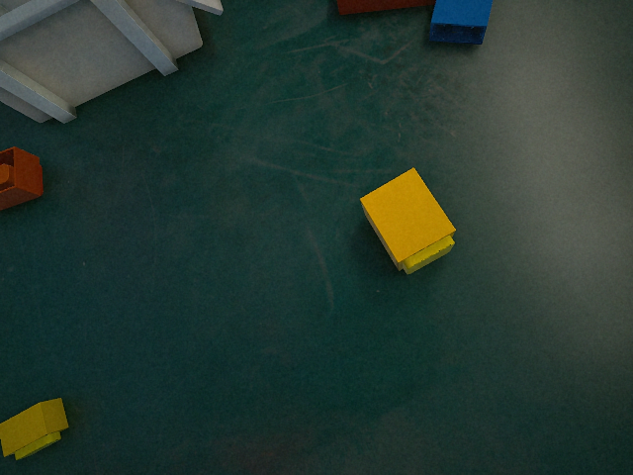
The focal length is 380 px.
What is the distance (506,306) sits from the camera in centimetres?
20.2

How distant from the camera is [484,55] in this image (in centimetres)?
23.4

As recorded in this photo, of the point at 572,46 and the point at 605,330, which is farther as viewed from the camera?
the point at 572,46

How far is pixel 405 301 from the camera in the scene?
0.214m

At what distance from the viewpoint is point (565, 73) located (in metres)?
0.221

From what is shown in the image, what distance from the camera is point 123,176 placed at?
27.4cm

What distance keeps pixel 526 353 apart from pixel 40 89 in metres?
0.346

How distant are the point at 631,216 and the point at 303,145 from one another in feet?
0.605

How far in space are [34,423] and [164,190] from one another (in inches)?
6.32

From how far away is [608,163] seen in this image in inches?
8.10

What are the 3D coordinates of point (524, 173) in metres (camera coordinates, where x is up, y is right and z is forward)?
(0.036, 0.116, 0.214)

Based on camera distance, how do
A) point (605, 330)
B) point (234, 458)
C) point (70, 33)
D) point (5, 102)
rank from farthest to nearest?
point (5, 102)
point (70, 33)
point (234, 458)
point (605, 330)

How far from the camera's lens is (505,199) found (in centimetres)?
21.3

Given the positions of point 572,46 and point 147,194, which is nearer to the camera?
point 572,46

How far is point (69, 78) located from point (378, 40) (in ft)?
0.709

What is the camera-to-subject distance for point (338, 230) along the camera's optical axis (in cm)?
23.1

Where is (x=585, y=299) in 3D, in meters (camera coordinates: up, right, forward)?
(-0.031, 0.136, 0.195)

